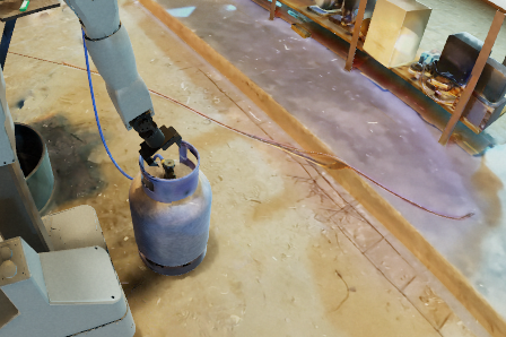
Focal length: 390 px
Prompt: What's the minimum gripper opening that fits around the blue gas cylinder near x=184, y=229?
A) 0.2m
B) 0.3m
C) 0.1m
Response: B

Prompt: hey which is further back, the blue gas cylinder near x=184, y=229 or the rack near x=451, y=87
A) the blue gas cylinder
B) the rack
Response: B

